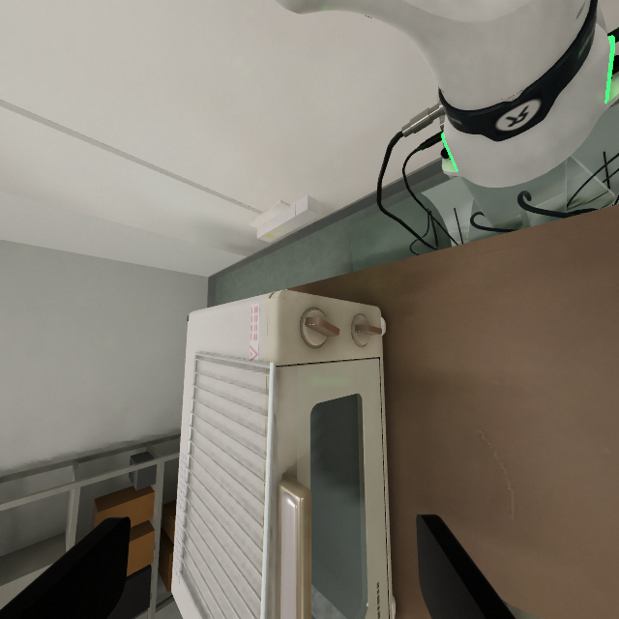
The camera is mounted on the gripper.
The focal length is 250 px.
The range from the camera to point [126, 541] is 7.2 centimeters.
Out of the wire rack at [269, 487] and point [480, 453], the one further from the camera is point [480, 453].
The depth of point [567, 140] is 28.4 centimeters.
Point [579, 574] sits 20.0 centimeters from the camera.
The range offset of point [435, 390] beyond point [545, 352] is 6.3 centimeters.
